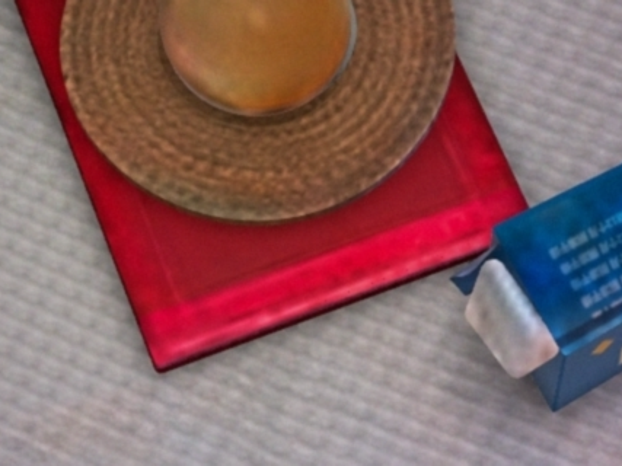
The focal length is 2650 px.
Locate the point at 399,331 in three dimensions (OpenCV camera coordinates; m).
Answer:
(0.034, 0.037, 1.011)

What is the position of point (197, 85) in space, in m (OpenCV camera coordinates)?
(-0.044, -0.057, 1.022)

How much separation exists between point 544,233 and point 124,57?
0.632ft

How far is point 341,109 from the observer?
40.75 inches

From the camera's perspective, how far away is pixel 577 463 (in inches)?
38.84

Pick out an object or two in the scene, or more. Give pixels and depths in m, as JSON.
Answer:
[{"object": "red booklet", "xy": [211, 300], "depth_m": 1.010}, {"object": "blue carton box", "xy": [570, 329], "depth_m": 0.947}]

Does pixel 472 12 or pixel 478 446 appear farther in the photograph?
pixel 472 12

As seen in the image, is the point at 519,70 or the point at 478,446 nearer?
the point at 478,446

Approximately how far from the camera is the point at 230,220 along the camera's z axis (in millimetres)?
1020

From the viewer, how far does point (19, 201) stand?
3.413ft

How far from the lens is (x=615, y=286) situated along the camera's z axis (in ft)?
3.129

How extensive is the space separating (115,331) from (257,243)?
0.064m

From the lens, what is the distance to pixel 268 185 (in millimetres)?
1023

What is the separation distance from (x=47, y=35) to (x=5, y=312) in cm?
11.7

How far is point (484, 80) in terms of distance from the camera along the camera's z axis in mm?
1055

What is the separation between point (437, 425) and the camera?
0.995 metres

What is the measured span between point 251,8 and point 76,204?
106mm
